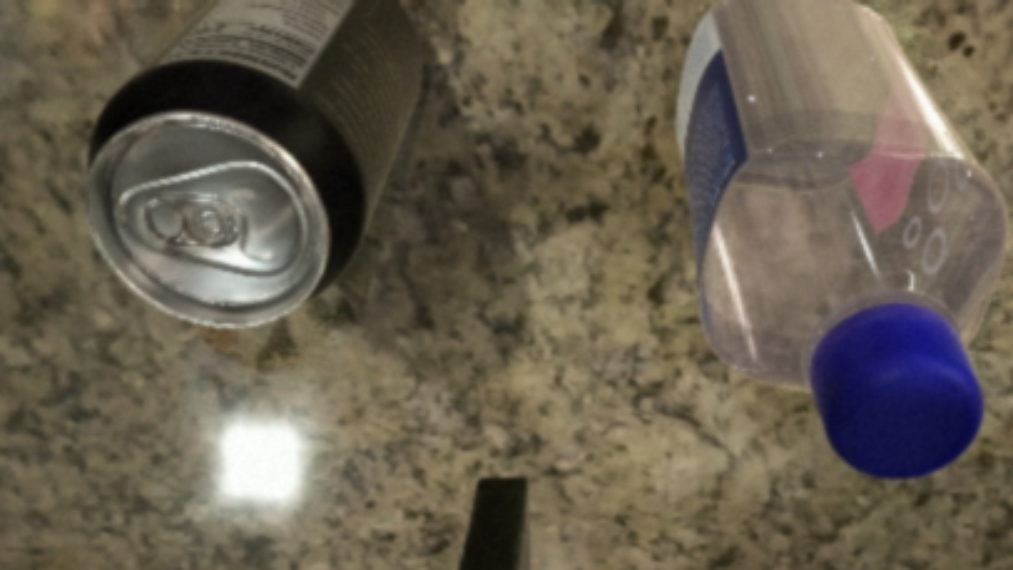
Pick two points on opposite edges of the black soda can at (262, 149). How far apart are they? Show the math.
Physical size ~ 6.3 cm
Edge pixels: (117, 92), (380, 195)
Apparent size = sqrt((380 - 117)**2 + (195 - 92)**2) = 282 px
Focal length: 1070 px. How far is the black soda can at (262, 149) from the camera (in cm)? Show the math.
Depth = focal length * physical size / apparent size = 1070 * 6.3 / 282 = 23.9 cm
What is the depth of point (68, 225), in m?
0.382
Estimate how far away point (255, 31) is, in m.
0.255
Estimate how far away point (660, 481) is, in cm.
44.6
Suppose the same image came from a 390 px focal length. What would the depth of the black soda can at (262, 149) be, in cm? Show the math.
Depth = focal length * physical size / apparent size = 390 * 6.3 / 282 = 8.7 cm
